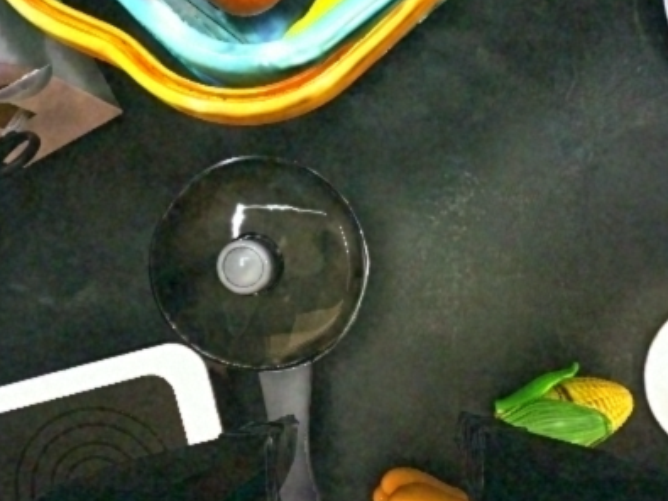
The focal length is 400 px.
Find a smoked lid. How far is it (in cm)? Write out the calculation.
Position in the image: (262, 273)
Endpoints: (148, 263), (368, 263)
Size in the image = 368 − 148 = 220 px
True size ≈ 11.7 cm
Depth = focal length × true size / size in the image = 400 × 11.7 / 220 = 21.3 cm
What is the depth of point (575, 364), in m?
0.24
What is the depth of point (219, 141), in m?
0.26
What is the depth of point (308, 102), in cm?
13.4
